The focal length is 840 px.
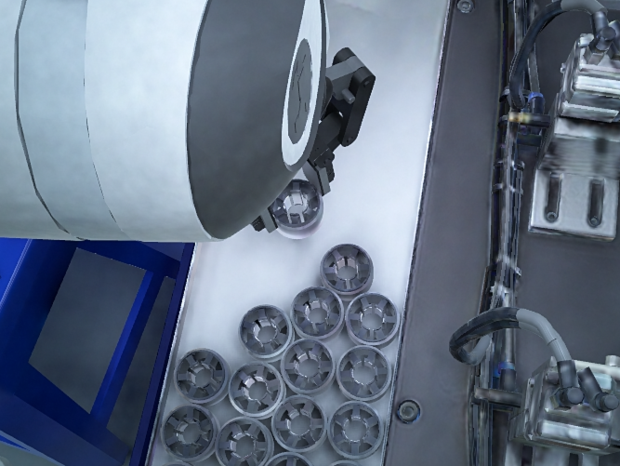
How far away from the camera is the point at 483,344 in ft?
1.67

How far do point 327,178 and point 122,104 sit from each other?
313 mm

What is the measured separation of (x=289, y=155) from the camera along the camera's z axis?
25.8 centimetres

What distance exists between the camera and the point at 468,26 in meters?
0.62

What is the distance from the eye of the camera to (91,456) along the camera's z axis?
1.27m

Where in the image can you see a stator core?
(296, 232)

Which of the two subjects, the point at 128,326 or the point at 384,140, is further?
the point at 128,326

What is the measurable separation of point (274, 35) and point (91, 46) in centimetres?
4.9

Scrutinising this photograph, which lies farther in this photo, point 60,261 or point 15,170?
point 60,261

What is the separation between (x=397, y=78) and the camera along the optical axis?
624mm

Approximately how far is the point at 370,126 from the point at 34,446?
783 mm

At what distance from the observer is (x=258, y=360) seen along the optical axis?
0.56 metres

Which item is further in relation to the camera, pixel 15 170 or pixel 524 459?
pixel 524 459

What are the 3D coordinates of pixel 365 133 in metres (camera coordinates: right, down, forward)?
(0.041, -0.073, 0.612)

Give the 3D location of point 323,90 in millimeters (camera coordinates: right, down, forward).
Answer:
(4, -49, 286)

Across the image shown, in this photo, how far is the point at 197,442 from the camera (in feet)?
1.74

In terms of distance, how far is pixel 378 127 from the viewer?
0.61 metres

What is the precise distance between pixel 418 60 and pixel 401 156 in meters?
0.08

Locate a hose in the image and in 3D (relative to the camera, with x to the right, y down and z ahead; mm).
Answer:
(484, 322), at (87, 45, 418)
